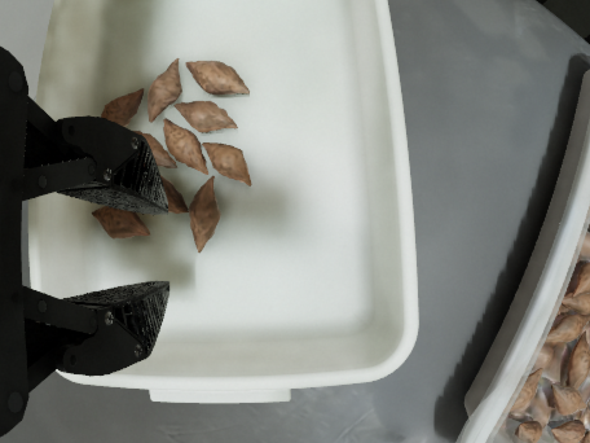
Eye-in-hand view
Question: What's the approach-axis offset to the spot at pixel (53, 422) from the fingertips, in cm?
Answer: 8

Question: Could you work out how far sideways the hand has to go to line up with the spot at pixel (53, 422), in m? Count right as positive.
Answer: -0.17

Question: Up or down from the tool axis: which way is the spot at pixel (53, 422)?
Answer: down

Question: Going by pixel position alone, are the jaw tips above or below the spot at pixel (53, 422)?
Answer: above

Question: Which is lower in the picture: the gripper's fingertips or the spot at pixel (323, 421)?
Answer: the spot at pixel (323, 421)

